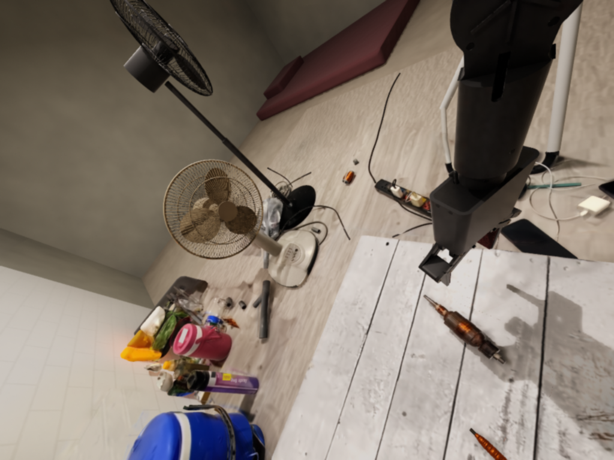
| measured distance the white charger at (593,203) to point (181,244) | 129.0 centimetres. |
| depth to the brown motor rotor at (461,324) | 37.9 centimetres. |
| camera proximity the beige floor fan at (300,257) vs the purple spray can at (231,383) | The purple spray can. |
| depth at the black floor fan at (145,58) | 80.8 centimetres. |
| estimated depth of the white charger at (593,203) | 58.8 centimetres. |
